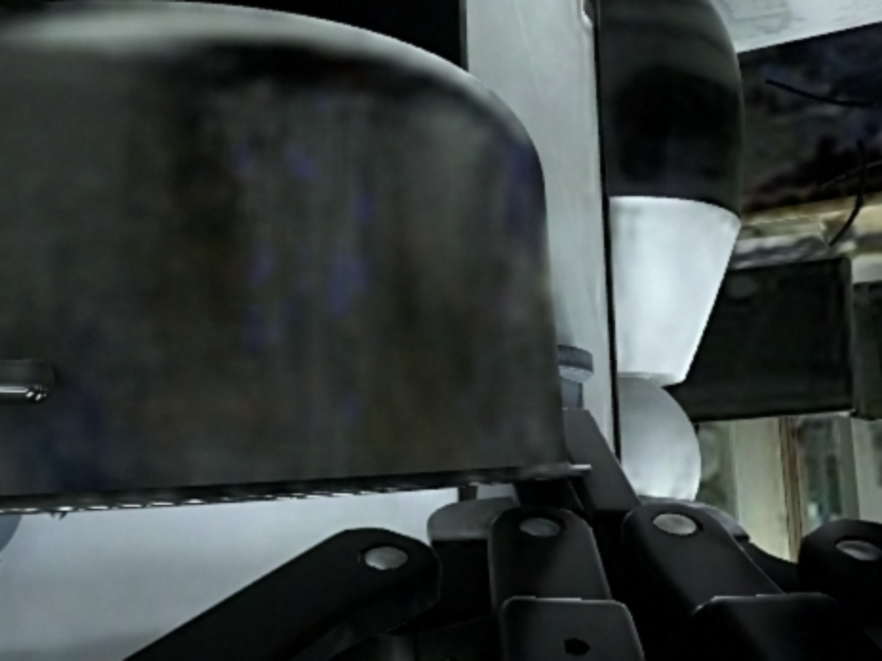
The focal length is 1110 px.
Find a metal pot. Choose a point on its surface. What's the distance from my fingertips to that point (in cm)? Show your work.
Where the fingertips would meet: at (533, 468), depth ~ 17.1 cm
Metal pot: at (260, 227), depth ~ 10.8 cm
Forward = object depth - fingertip depth = 10.8 - 17.1 = -6.3 cm
Right of the fingertips ~ -3.8 cm
Down from the fingertips ~ -3.2 cm
Total distance = sqrt(forward**2 + right**2 + down**2) = sqrt((-6.3)**2 + (-3.8)**2 + (-3.2)**2) = 8.0 cm
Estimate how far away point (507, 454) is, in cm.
12.3
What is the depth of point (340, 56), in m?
0.116
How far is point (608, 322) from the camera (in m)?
0.826
